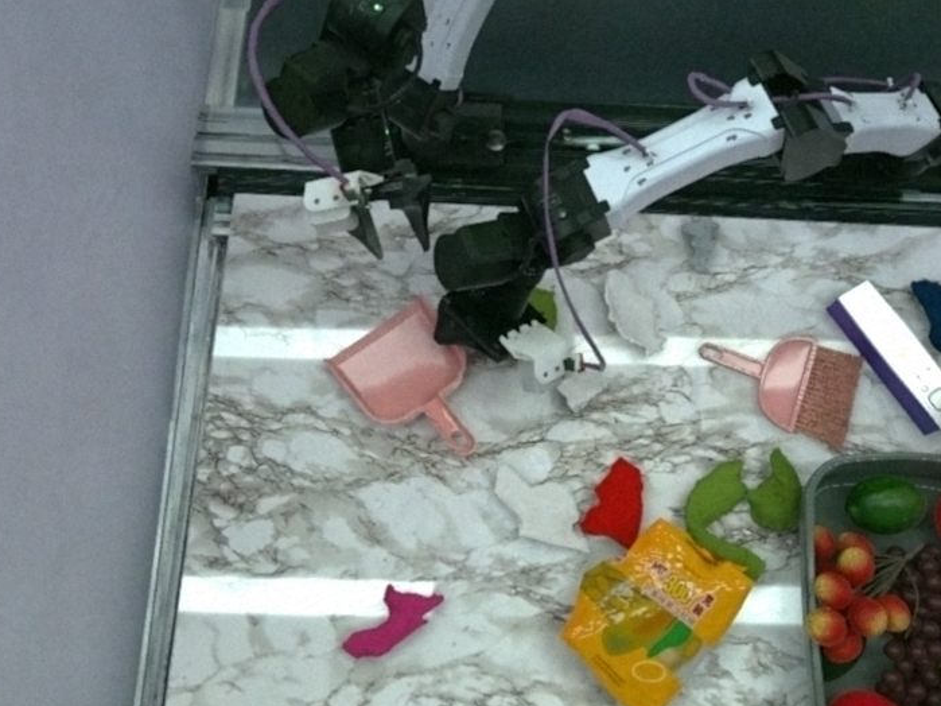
[request] Estimate depth: the pink dustpan @ 391,353.
a: 507 mm b: 1064 mm
[reply] b: 1064 mm
[request] I'd like to know the width of the orange snack bag @ 656,637.
a: 305 mm b: 142 mm c: 208 mm d: 446 mm
[reply] b: 142 mm
[request] How far would I have to move to get from the orange snack bag @ 656,637 to the pink dustpan @ 391,353 in a straight line?
a: 1597 mm b: 1040 mm c: 678 mm d: 442 mm
[reply] d: 442 mm
[request] What's the depth of the orange snack bag @ 656,637 in this frame?
a: 3724 mm b: 902 mm c: 1833 mm
[reply] b: 902 mm
